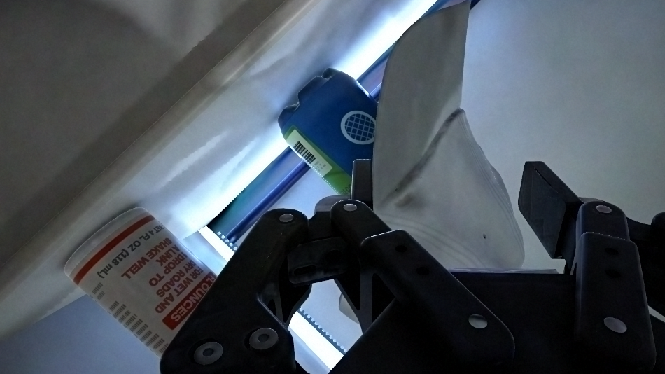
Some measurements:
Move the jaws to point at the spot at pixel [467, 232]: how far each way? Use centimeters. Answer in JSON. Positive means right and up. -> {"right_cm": 3.4, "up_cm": -7.4}
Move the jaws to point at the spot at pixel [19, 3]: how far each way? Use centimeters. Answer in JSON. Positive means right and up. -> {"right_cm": -17.2, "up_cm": 6.7}
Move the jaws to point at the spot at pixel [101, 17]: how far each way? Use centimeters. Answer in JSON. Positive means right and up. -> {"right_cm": -14.2, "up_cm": 6.2}
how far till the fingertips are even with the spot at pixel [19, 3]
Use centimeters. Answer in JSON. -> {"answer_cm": 1.8}
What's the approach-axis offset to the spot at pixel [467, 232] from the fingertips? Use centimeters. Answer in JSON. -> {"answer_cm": 7.1}
